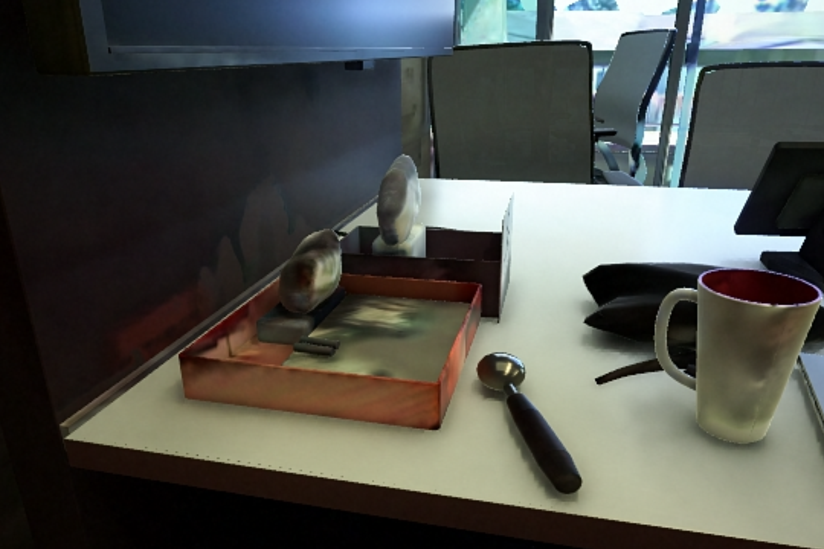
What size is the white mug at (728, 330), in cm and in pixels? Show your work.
Physical span: about 12.7 cm
Opposite edges: (695, 411), (754, 270)
Span in pixels = sqrt((754 - 695)^2 + (411 - 270)^2) = 153 px
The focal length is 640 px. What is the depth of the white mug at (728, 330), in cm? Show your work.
Distance from the camera = focal length * physical span / span in pixels = 640 * 12.7 / 153 = 53.1 cm
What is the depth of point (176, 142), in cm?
66.9
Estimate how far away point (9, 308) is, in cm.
50.3
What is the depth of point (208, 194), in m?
0.736
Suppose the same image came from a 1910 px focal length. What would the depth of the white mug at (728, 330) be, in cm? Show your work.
Distance from the camera = focal length * physical span / span in pixels = 1910 * 12.7 / 153 = 158.5 cm
